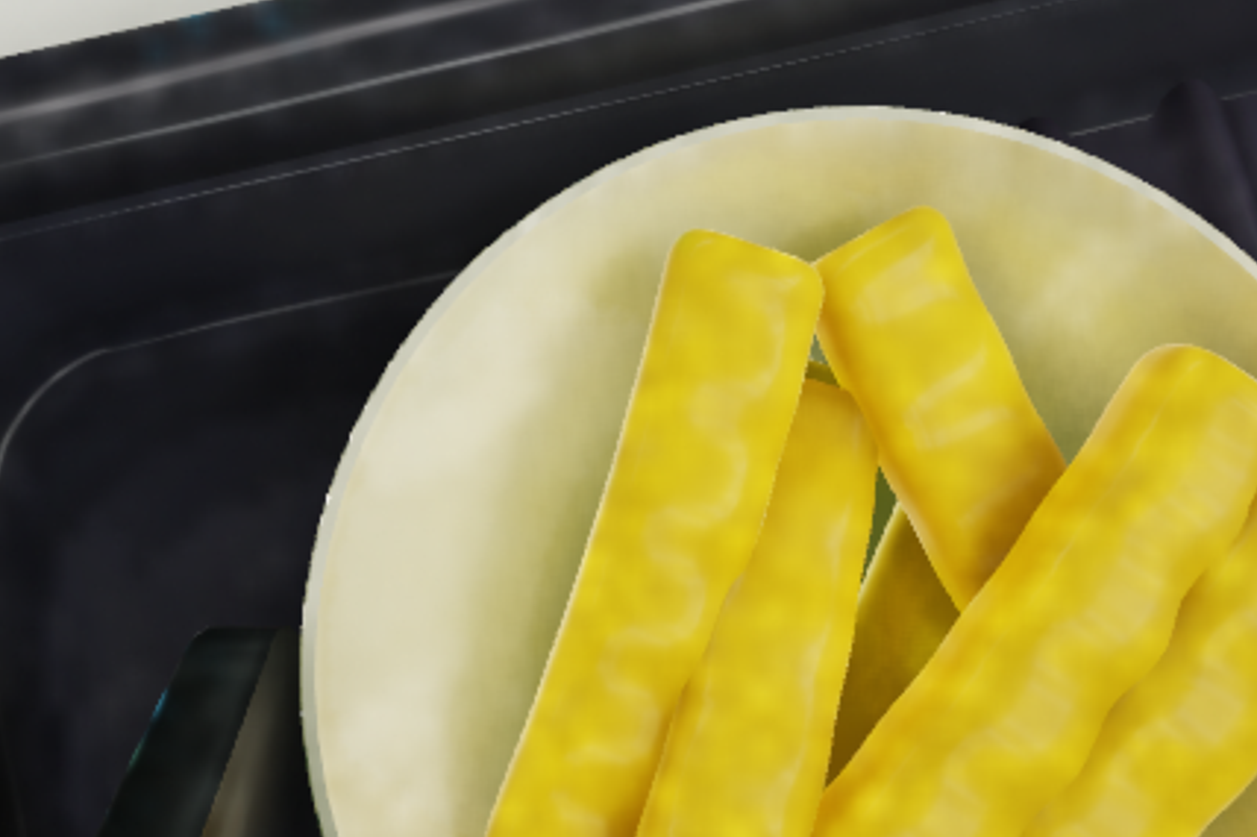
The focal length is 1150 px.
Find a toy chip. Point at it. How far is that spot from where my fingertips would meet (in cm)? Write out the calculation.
Where the fingertips would meet: pixel (832, 598), depth ≈ 10.1 cm
Toy chip: pixel (738, 744), depth ≈ 8.4 cm
Forward = object depth − fingertip depth = 8.4 − 10.1 = -1.7 cm
Right of the fingertips ≈ -1.0 cm
Down from the fingertips ≈ 0.8 cm
Distance = √(forward² + right² + down²) = √((-1.7)² + (-1.0)² + 0.8²) = 2.1 cm
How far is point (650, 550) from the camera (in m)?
0.086
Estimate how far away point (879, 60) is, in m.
0.110
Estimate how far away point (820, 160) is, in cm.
9.2
